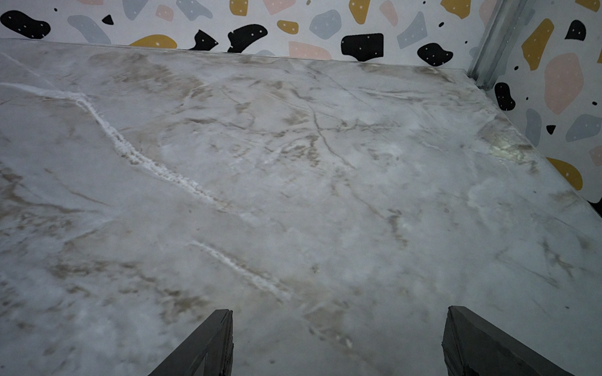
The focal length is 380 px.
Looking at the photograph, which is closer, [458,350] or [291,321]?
[458,350]

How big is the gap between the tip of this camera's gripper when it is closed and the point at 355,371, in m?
0.101

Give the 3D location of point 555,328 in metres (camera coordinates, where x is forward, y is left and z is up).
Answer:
(0.212, -0.142, -0.078)

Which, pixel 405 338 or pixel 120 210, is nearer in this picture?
pixel 405 338

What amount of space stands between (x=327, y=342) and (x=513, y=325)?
10.6cm

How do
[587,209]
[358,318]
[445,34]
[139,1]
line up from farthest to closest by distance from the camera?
1. [445,34]
2. [139,1]
3. [587,209]
4. [358,318]

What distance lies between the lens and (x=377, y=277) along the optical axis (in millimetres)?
224

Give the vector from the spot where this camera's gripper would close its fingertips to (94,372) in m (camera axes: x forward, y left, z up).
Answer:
(0.071, 0.101, -0.046)

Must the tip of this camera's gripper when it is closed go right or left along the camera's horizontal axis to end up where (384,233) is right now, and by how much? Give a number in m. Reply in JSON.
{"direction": "right", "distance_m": 0.046}

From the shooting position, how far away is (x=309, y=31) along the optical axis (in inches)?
18.71

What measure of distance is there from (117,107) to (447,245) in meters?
0.284

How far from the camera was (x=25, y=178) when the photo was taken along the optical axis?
0.252 metres

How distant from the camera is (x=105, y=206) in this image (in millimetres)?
242

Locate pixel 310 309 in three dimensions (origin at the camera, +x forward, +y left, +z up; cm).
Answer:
(20.4, -0.5, -6.5)

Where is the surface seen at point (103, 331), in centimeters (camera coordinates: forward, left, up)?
(18.3, 9.5, -6.9)

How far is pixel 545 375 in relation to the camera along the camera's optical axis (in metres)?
0.063

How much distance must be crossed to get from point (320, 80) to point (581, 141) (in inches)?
10.79

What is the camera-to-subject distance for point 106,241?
222 mm

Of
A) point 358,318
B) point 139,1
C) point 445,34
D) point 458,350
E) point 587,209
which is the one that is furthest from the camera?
point 445,34

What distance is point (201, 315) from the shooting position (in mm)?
194

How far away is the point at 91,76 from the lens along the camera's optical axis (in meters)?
0.360

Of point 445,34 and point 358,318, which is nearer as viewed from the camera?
point 358,318

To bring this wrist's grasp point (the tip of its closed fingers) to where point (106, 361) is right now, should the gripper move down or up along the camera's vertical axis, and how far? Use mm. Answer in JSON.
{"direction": "down", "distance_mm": 43}

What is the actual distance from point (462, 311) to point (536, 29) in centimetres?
47.9

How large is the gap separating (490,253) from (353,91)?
218 mm

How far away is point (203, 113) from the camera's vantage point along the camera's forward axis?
1.096 feet

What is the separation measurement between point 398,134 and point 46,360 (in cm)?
29.4
